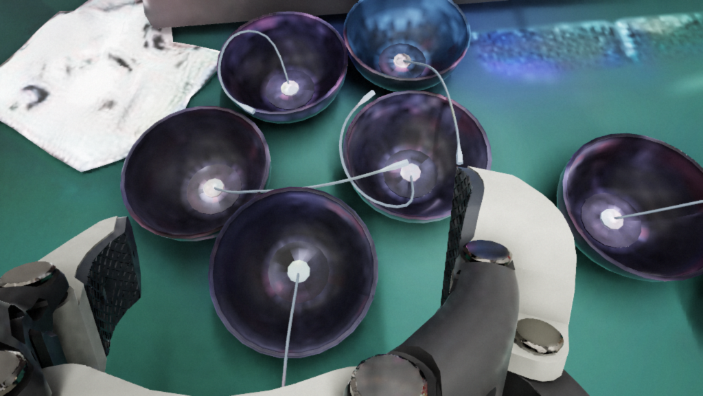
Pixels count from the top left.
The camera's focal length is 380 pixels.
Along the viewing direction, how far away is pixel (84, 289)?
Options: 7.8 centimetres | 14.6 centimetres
7.8 centimetres
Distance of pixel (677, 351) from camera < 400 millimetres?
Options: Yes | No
Yes
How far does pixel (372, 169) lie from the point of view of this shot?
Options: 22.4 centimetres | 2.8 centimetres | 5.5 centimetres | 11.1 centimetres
22.4 centimetres
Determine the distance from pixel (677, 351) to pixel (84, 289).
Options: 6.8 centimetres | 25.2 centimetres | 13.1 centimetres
25.2 centimetres
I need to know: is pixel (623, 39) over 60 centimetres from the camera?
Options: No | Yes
No
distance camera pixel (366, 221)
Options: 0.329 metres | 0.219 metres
0.219 metres
